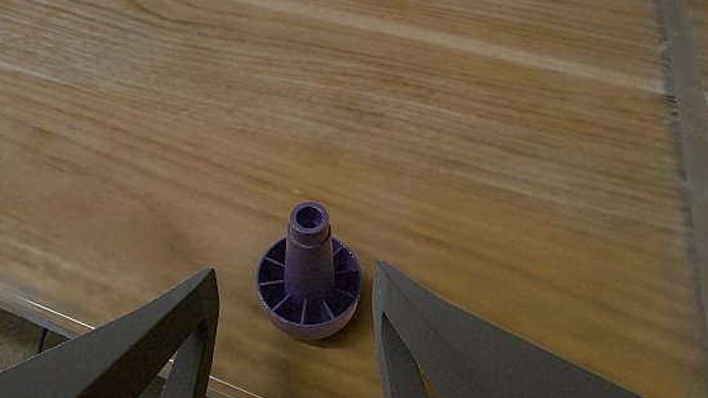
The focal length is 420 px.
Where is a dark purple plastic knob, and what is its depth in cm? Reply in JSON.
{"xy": [308, 259], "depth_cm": 11.8}
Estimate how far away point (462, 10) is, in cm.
25.7
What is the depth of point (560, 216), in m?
0.17
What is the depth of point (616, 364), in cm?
14.1
